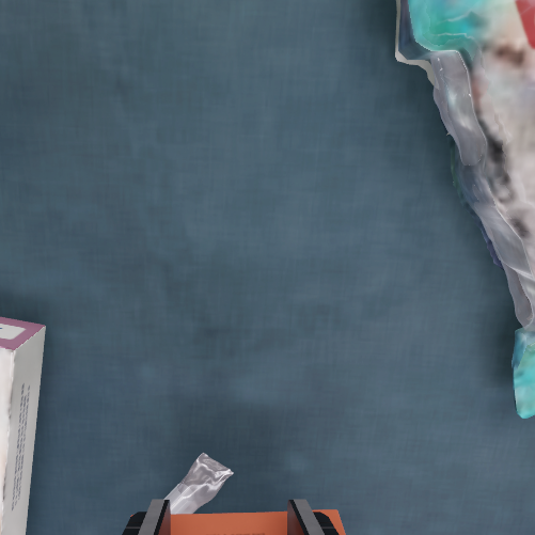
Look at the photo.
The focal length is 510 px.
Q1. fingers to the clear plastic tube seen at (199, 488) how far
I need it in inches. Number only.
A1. 3.0

